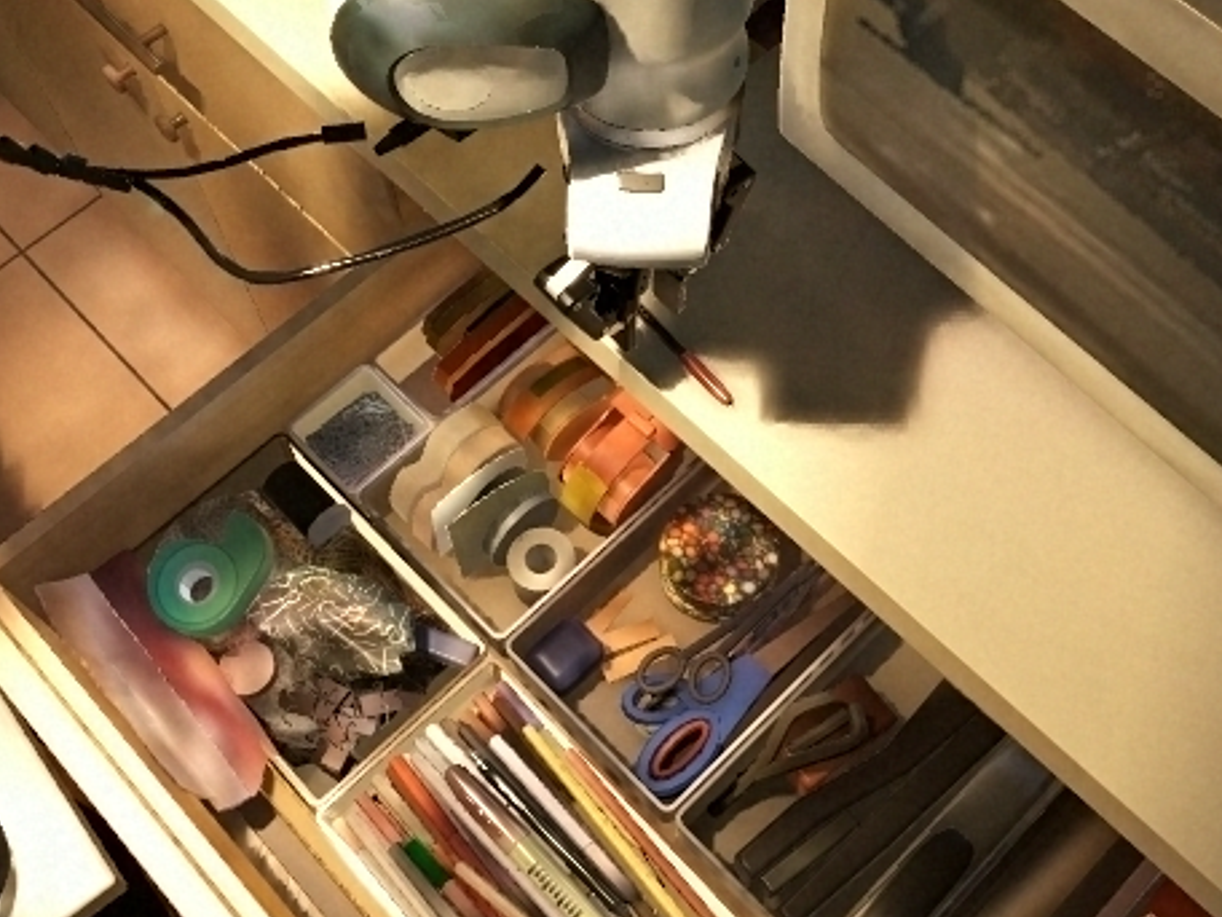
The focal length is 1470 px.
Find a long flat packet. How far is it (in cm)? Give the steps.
Location: (218, 725)
Endpoints: (119, 710), (203, 647)
Size in the image = √((203 − 119)² + (710 − 647)²) = 105 px
True size ≈ 6.7 cm
Depth = focal length × true size ÷ size in the image = 1470 × 6.7 ÷ 105 = 93.8 cm
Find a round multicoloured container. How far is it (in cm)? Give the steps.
Location: (708, 551)
Endpoints: (659, 559), (779, 559)
Size in the image = 779 − 659 = 120 px
True size ≈ 8.0 cm
Depth = focal length × true size ÷ size in the image = 1470 × 8.0 ÷ 120 = 98.0 cm
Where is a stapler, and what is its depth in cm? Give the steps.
Location: (949, 856)
Endpoints: (924, 830), (972, 873)
Size in the image = √((972 − 924)² + (873 − 830)²) = 64 px
True size ≈ 3.6 cm
Depth = focal length × true size ÷ size in the image = 1470 × 3.6 ÷ 64 = 82.7 cm
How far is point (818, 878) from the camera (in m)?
0.88
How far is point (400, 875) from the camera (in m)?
0.90
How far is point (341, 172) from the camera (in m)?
1.08
